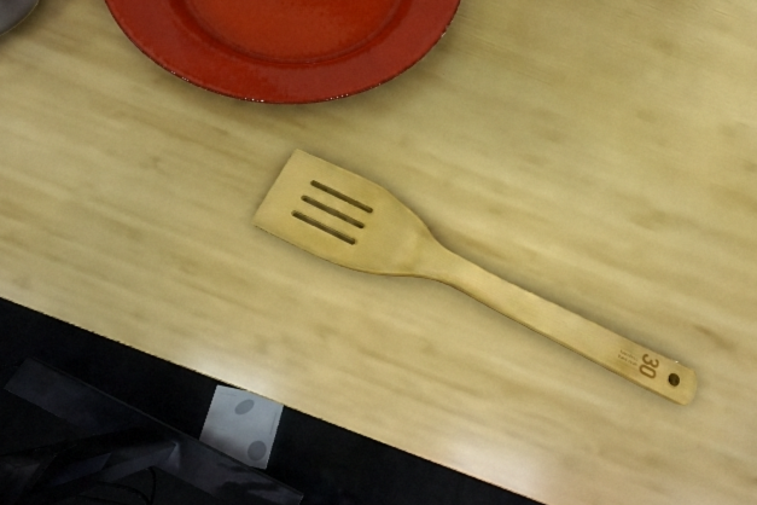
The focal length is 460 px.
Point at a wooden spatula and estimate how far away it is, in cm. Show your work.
Position in the image: (378, 247)
Edge pixels: (271, 186), (696, 375)
Size in pixels = sqrt((696 - 271)**2 + (375 - 186)**2) = 465 px
Real size ~ 29.6 cm
Depth = focal length * real size / size in pixels = 460 * 29.6 / 465 = 29.3 cm
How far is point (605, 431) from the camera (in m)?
0.286
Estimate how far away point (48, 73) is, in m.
0.310
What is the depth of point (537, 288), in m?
0.308
